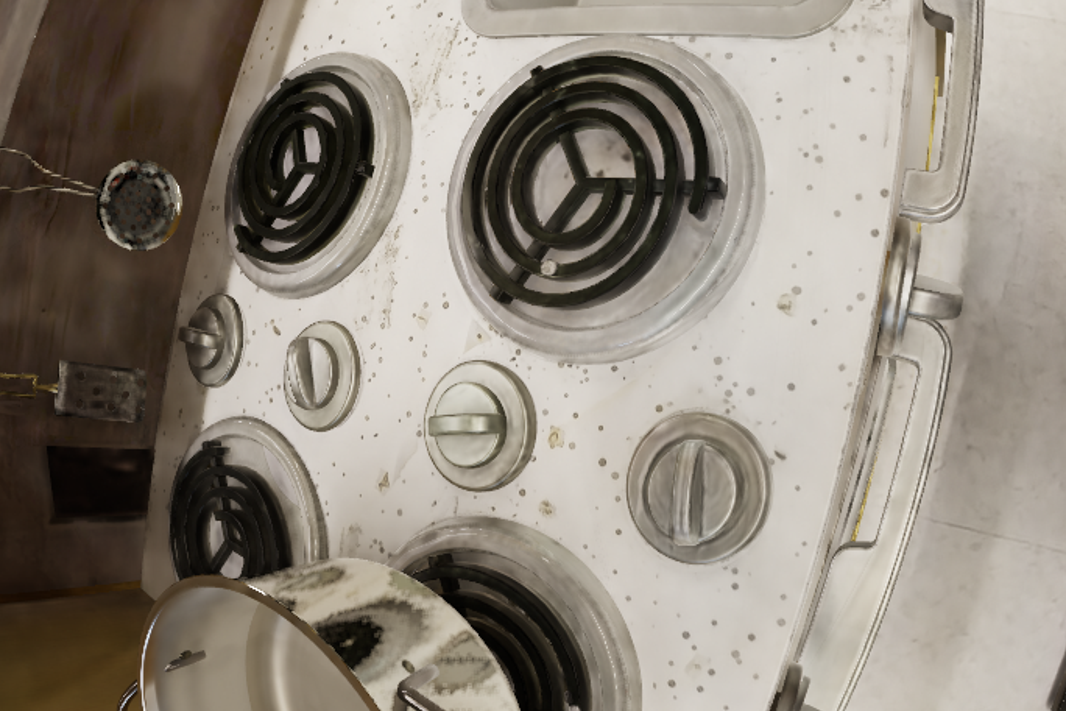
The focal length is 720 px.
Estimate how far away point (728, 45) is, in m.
0.256
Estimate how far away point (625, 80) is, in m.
0.269
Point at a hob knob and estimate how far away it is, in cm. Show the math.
Pixel: (683, 474)
Endpoints: (657, 528), (729, 456)
Apparent size = √((729 − 657)² + (528 − 456)²) = 102 px
Actual size ≈ 3.5 cm
Depth = focal length × actual size / apparent size = 720 × 3.5 / 102 = 24.7 cm
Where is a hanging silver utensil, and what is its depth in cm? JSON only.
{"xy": [103, 215], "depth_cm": 29.9}
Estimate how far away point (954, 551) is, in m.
0.674
